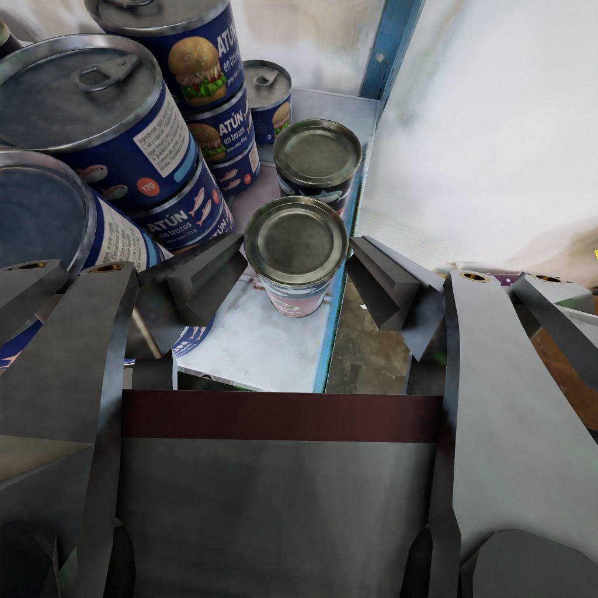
- Compare the metal can at (289, 253) with the surface at (198, 113): which one is closer to the camera?
= metal can at (289, 253)
- Tell me how far into the scene the surface at (48, 147) sits, measured from the camera. Use m.
= 0.08
- Using depth, how far is the metal can at (289, 253) from the surface at (198, 113)? Use m.
= 0.15
- Say the depth of the surface at (114, 291). Use m.
= 0.03
